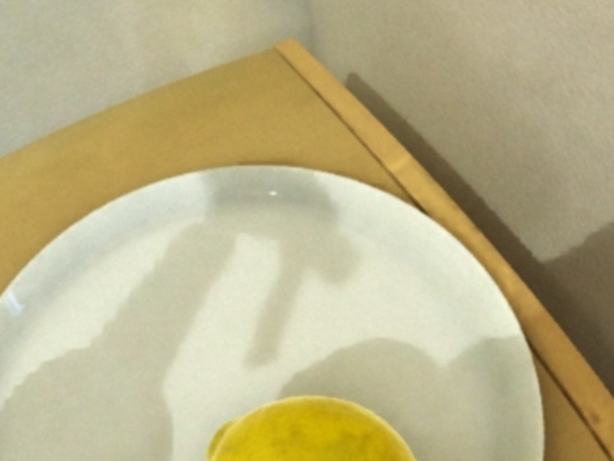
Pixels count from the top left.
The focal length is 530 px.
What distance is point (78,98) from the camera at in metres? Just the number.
0.543

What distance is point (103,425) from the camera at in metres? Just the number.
0.209

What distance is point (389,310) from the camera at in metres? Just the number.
0.237

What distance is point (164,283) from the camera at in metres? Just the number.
0.256

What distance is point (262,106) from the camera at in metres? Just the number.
0.355

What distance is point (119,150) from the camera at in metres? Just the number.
0.339

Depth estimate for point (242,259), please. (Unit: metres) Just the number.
0.262

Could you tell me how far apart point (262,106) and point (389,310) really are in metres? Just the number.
0.182

